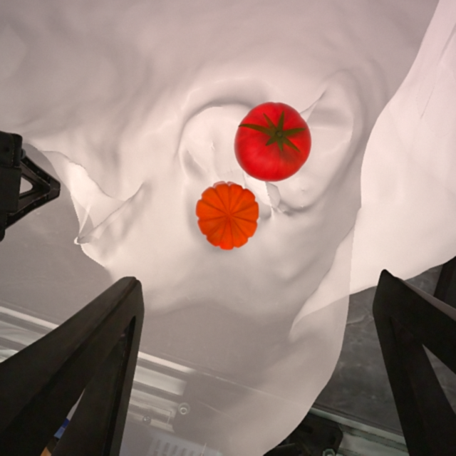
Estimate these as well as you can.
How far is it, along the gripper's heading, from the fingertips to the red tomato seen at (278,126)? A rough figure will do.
23cm
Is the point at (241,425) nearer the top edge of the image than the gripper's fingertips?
No
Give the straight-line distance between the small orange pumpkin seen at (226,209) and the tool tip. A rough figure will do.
22cm
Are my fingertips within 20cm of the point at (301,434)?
No
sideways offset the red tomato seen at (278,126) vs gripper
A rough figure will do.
4cm to the right
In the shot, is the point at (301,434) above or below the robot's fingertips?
Below
